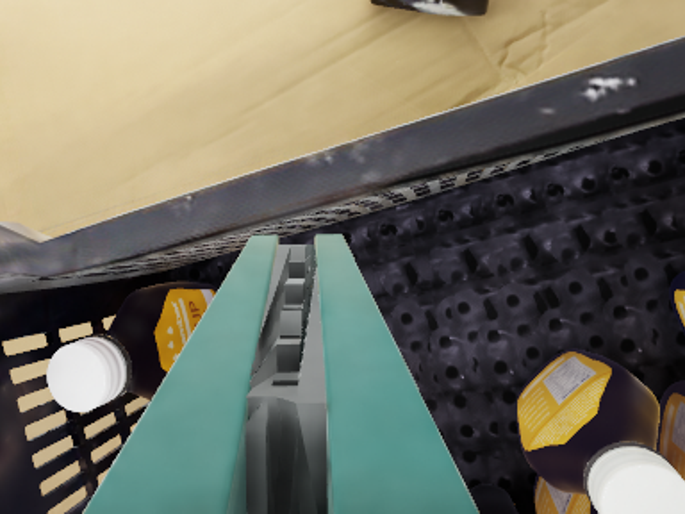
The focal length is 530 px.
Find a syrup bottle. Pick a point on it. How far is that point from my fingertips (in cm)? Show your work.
Where the fingertips would meet: at (298, 313), depth ≈ 8.0 cm
Syrup bottle: at (573, 384), depth ≈ 31.1 cm
Ahead = object depth − fingertip depth = 31.1 − 8.0 = 23.1 cm
Right of the fingertips ≈ 15.5 cm
Down from the fingertips ≈ 6.7 cm
Total distance = √(ahead² + right² + down²) = √(23.1² + 15.5² + 6.7²) = 28.6 cm
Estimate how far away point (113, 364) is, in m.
0.279
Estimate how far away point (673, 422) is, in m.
0.338
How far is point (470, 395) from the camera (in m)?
0.395
